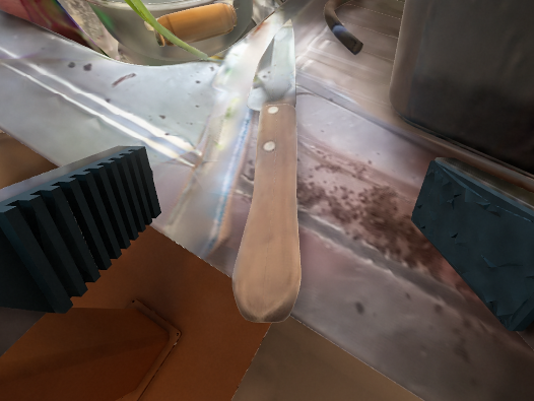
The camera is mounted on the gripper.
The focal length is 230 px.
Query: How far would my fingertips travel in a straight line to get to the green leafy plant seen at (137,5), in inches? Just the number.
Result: 6.5
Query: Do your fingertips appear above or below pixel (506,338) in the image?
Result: above
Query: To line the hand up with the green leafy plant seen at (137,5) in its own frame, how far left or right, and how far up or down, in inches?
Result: left by 3.7, up by 2.9
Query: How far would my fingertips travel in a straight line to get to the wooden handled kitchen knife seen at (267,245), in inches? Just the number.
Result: 1.3
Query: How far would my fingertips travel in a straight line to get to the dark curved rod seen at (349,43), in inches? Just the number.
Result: 7.0
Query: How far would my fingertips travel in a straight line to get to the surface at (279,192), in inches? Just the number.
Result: 1.4
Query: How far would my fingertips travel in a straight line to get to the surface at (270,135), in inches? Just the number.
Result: 2.5
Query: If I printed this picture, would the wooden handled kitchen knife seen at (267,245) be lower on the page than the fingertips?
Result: yes
